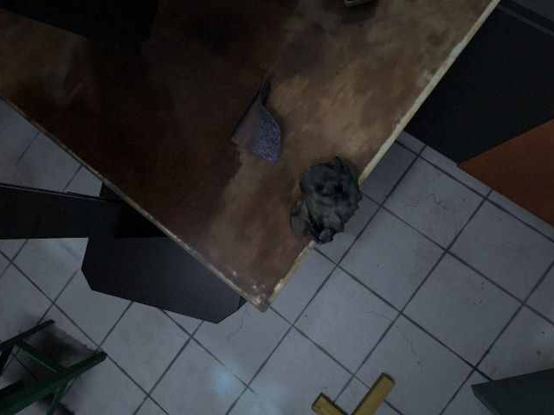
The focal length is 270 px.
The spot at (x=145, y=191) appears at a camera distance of 20.6 inches.
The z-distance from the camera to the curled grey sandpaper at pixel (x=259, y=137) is 19.4 inches.
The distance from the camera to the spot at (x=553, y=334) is 38.8 inches.
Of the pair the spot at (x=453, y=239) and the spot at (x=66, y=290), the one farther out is the spot at (x=66, y=290).
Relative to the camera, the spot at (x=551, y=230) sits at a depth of 40.0 inches.
